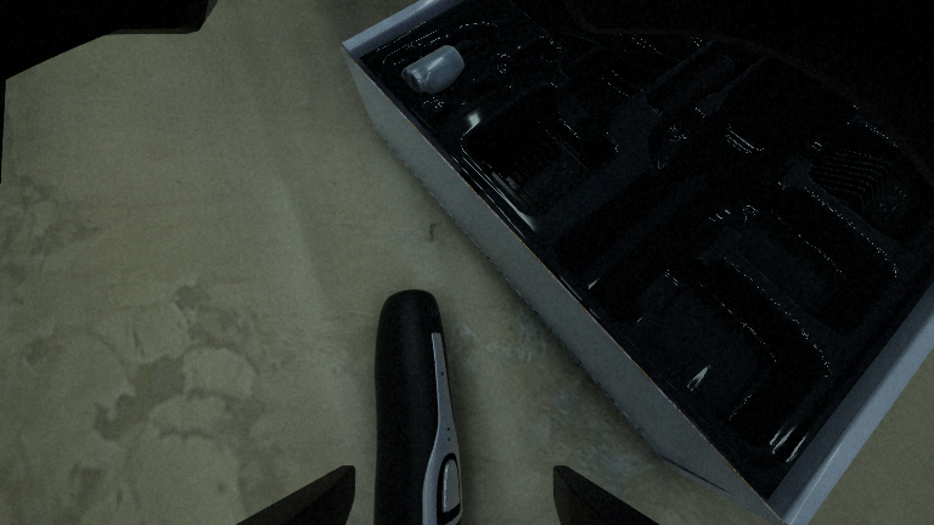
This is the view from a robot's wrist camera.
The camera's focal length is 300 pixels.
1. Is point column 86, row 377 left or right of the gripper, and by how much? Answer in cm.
Close to 20.6 centimeters left.
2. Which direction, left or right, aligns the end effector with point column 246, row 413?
For point column 246, row 413, it's left.
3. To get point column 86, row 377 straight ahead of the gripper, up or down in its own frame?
It's up in the gripper's frame.
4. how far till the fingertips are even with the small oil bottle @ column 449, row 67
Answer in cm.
5.3 centimeters from the fingertips.
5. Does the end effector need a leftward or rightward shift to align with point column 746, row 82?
It's right for point column 746, row 82.
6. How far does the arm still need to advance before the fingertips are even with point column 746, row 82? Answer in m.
Around 0.068 meters to go.
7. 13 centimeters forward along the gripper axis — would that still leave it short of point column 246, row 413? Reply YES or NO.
NO.
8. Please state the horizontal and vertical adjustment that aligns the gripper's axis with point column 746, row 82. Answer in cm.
You'd move 17.0 centimeters right and 18.3 centimeters up.
